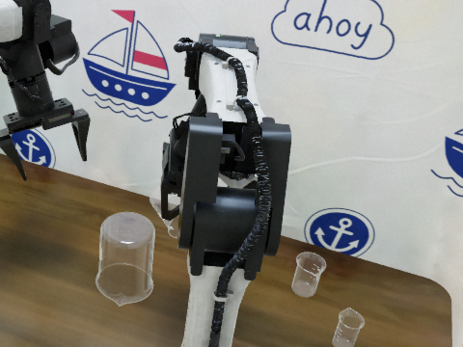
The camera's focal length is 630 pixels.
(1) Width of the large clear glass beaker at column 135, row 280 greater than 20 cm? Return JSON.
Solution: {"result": false}
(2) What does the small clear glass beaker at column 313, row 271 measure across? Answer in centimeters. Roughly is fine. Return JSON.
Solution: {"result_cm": 4}
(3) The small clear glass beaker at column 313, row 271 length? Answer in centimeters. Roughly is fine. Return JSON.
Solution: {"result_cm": 8}
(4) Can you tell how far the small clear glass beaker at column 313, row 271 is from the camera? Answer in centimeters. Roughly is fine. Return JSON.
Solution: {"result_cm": 108}
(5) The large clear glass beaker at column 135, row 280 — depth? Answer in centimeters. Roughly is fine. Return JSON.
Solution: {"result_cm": 101}
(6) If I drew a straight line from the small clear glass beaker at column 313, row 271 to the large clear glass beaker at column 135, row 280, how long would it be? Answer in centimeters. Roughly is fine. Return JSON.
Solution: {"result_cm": 31}
